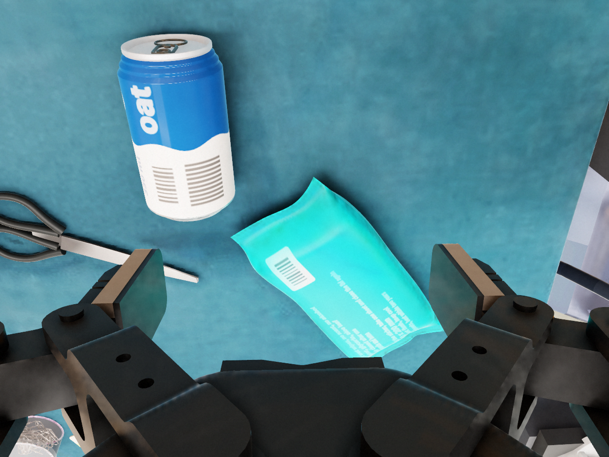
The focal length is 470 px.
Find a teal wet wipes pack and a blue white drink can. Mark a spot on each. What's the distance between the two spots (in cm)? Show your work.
Teal wet wipes pack: at (329, 269), depth ≈ 38.7 cm
Blue white drink can: at (171, 105), depth ≈ 27.9 cm
Gap across the image ≈ 14.6 cm
Depth gap = 38.7 - 27.9 = 10.8 cm
Distance = sqrt(gap across the image^2 + depth gap^2) = sqrt(14.6^2 + 10.8^2) = 18.2 cm
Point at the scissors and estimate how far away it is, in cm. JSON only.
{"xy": [51, 240], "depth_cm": 40.0}
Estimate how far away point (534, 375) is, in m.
0.104
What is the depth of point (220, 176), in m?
0.321
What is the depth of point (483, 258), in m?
0.443
